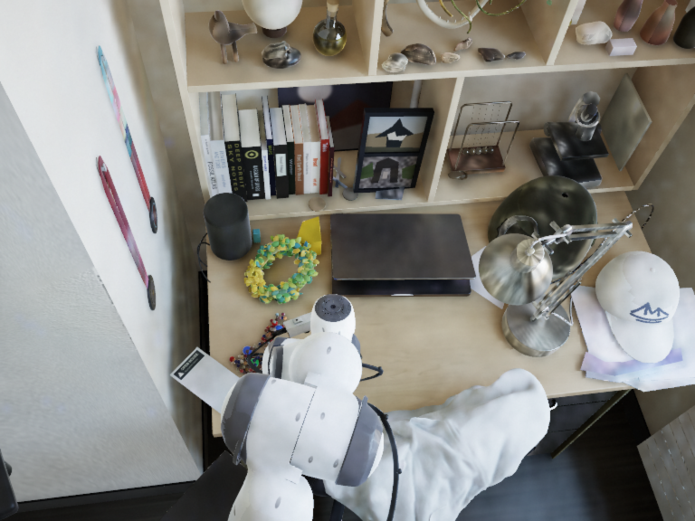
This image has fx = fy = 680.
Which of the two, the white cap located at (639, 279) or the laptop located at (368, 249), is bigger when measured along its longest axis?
the laptop
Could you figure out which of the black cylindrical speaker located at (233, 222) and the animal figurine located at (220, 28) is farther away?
the black cylindrical speaker
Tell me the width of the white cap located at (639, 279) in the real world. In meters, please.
around 0.18 meters
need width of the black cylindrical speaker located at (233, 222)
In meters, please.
around 0.11 meters
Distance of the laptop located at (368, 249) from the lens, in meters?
around 1.72 meters
